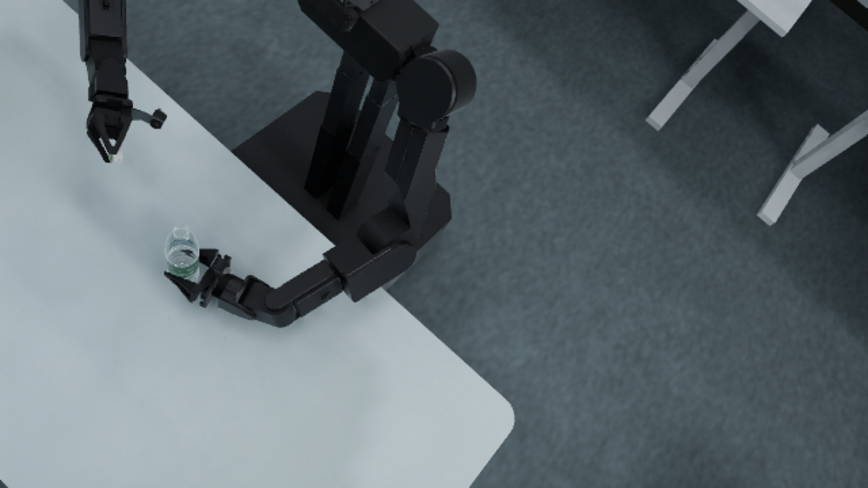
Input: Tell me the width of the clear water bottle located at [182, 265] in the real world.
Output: 0.06 m
